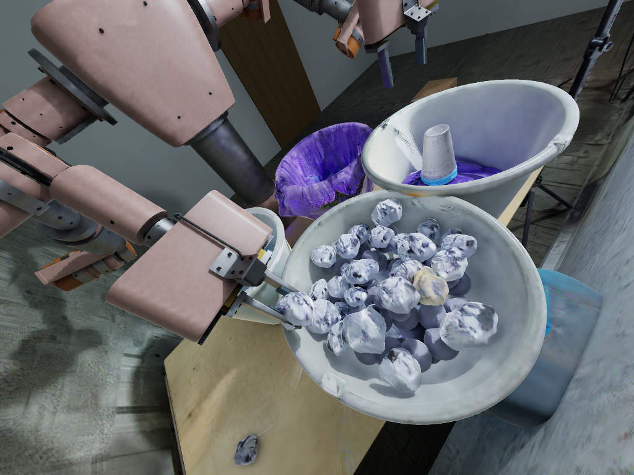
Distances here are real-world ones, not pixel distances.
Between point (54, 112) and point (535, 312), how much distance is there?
0.925 metres

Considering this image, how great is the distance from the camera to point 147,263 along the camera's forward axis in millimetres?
185

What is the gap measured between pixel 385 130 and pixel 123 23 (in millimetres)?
612

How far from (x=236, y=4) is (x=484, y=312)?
93.0 cm

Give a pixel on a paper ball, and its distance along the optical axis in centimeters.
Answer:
(298, 302), 22.9 centimeters

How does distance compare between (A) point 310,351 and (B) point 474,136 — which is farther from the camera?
(B) point 474,136

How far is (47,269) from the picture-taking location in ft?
1.215

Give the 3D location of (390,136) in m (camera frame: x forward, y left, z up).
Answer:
(0.493, -0.174, 0.238)

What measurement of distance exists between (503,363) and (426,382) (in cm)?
9.7

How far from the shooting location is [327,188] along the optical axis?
473mm

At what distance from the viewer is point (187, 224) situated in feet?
0.696

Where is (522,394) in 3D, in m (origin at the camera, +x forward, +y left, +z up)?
(0.346, -0.342, -0.261)

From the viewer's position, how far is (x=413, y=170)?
0.563m

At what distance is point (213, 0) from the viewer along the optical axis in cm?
55.8

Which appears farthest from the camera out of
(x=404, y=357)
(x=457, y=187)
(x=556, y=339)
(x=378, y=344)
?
(x=556, y=339)

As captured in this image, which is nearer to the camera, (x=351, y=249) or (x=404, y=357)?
(x=404, y=357)

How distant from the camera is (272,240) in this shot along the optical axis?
2.013ft

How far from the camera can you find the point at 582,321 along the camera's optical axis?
1.177 feet
